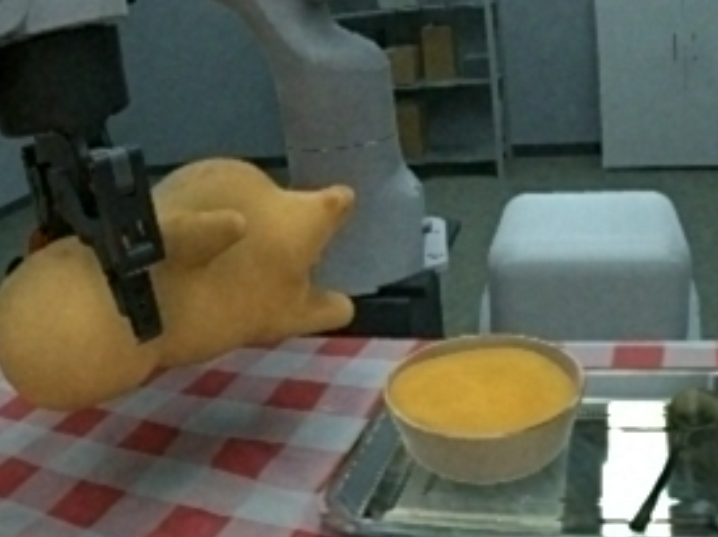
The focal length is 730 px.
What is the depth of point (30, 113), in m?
0.322
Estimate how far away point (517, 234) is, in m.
0.732
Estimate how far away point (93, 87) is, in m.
0.333
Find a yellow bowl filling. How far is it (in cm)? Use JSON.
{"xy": [412, 396], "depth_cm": 41.3}
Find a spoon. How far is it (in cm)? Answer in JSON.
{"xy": [690, 409], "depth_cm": 44.2}
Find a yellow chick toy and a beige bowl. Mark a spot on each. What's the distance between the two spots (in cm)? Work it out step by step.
Yellow chick toy: at (61, 362), depth ≈ 33.6 cm
Beige bowl: at (541, 441), depth ≈ 36.9 cm
Difference in the image plane ≈ 24.7 cm
Depth difference = 36.9 − 33.6 = 3.3 cm
Distance = √(difference in the image plane² + depth difference²) = √(24.7² + 3.3²) = 24.9 cm
